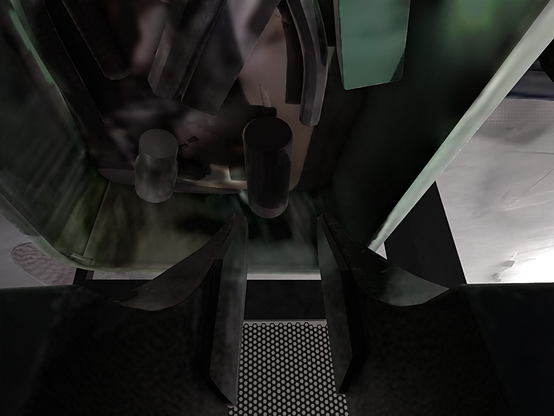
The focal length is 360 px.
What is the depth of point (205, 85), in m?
0.11
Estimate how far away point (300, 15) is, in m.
0.09
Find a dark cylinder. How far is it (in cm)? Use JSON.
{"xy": [277, 154], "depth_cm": 12.4}
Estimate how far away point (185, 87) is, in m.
0.11
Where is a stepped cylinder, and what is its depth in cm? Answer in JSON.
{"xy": [155, 161], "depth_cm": 13.0}
